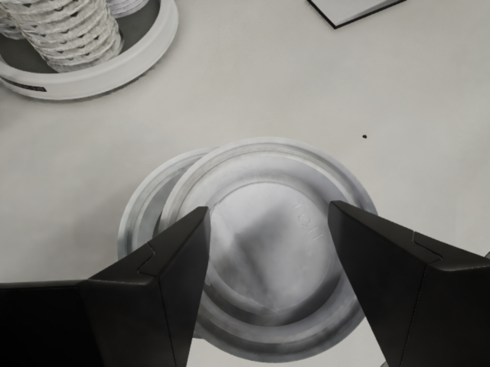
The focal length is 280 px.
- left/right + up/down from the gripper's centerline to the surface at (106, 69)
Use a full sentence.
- The sideways and vertical offset from the gripper's axis to the surface at (106, 69) is 15.0 centimeters to the left and 4.9 centimeters up.
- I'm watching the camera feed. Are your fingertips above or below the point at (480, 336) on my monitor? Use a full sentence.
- In the camera image, the fingertips are above the point at (480, 336).
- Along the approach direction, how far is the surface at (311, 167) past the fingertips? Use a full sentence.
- Ignoring sideways offset, the surface at (311, 167) is ahead of the fingertips along the tool axis by 2.7 centimeters.
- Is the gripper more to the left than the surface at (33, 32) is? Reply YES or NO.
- NO.
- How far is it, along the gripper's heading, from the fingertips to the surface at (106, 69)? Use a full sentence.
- For the fingertips to be even with the surface at (106, 69), the arm must advance 22.5 centimeters.
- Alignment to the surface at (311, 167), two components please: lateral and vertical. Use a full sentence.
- Getting the TCP in line with the surface at (311, 167) takes 2.2 centimeters to the right and 1.1 centimeters up.
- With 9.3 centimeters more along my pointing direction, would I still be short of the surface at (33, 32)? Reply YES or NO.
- YES.
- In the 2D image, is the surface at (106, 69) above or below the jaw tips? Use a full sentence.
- In the 2D image, the surface at (106, 69) is above the jaw tips.
